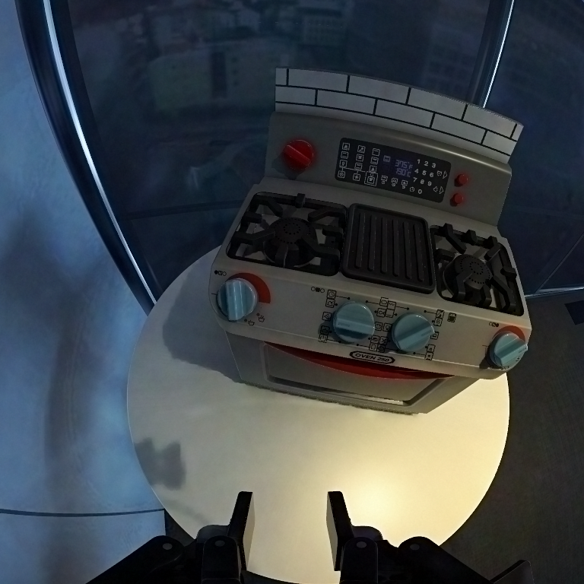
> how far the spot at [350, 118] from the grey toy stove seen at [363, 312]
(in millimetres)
268 millimetres
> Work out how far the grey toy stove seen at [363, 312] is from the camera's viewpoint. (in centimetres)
28.5 centimetres
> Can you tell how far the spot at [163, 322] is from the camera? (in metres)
0.680 metres
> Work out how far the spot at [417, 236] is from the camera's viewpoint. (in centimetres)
33.8 centimetres
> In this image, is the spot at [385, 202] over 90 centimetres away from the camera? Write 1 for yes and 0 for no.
0
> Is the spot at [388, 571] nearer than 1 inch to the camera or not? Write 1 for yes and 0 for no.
0
